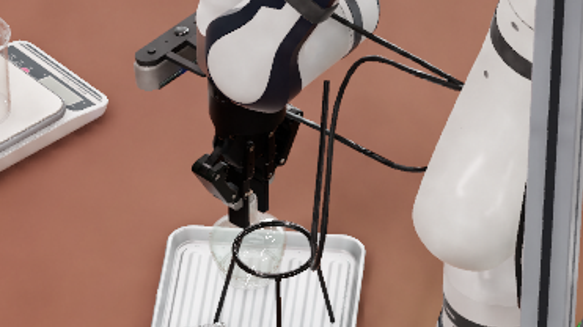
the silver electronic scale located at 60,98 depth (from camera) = 4.04 metres.
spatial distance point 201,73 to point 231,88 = 0.18 metres.
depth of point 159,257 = 3.90 metres.
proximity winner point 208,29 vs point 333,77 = Point 208,29.
